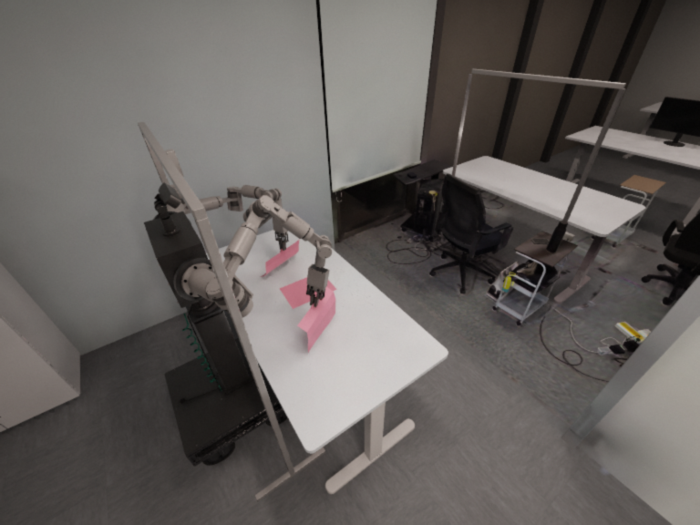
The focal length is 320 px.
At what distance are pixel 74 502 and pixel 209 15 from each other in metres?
2.984

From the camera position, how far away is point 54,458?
1.984 meters

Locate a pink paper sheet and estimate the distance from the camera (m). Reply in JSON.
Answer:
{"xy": [311, 324], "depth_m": 1.511}

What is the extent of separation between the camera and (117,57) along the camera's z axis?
73.33 inches

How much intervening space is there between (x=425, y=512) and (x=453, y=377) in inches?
34.51

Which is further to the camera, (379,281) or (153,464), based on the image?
(379,281)

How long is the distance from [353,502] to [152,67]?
282.2 cm

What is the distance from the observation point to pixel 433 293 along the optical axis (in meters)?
3.048

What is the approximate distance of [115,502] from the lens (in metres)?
1.790

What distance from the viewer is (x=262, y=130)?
254.0 cm

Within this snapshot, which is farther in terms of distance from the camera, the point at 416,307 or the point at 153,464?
the point at 416,307

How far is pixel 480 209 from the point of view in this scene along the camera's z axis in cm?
250.7

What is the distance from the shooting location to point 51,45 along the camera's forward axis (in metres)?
1.696

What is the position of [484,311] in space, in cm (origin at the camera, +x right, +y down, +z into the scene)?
(120.2, 43.6, 285.4)

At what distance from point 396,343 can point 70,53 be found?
2.360 metres

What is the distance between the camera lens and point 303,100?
261.0 cm

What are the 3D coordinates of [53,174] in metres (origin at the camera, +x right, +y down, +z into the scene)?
(-1.815, -0.538, 1.953)

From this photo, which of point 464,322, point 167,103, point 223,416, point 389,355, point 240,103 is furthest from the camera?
point 464,322
